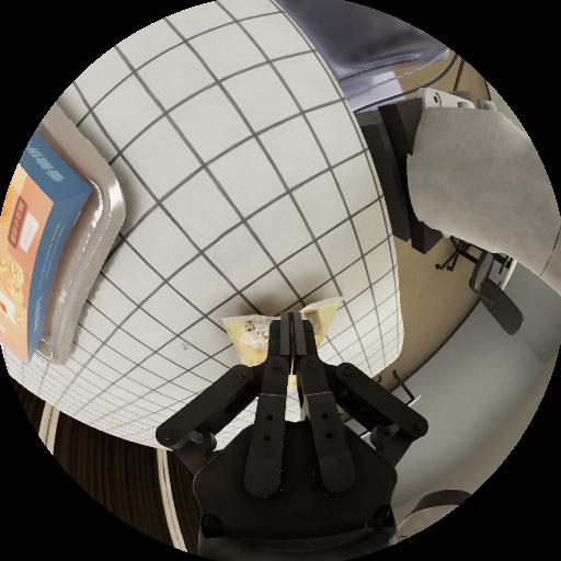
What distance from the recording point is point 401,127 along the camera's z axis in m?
0.107

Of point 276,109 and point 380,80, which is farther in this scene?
point 380,80

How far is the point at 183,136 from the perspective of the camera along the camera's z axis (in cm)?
9.0

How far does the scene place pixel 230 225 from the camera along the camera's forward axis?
132 millimetres

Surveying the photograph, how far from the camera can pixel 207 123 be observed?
0.296 feet

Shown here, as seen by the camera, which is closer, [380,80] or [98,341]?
[98,341]

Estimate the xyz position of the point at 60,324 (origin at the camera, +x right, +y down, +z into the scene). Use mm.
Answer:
(-223, 45, 107)

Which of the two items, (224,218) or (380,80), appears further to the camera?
(380,80)

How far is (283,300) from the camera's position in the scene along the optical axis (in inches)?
7.25

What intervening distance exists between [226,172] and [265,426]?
0.457 ft

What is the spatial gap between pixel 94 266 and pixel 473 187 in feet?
0.918

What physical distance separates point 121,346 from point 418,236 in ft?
1.140

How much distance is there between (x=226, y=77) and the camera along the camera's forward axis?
7.4 cm

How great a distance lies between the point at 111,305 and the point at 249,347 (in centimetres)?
13.0

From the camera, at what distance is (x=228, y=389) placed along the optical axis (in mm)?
81

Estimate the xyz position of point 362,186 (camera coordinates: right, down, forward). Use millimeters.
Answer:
(70, -80, 147)

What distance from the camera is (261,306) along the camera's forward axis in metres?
0.179

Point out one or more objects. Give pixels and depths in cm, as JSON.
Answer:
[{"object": "grey tray", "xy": [87, 254], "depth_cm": 9.3}]
